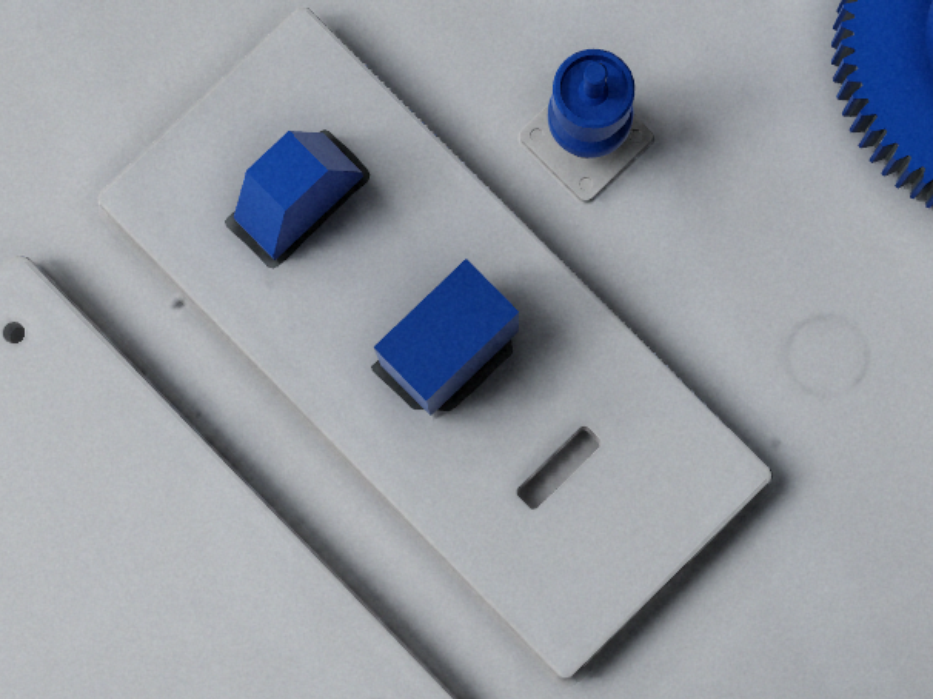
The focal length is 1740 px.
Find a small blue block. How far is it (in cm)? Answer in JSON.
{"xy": [268, 205], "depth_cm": 28.5}
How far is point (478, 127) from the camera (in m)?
0.31
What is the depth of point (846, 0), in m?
0.30
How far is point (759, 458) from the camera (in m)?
0.30
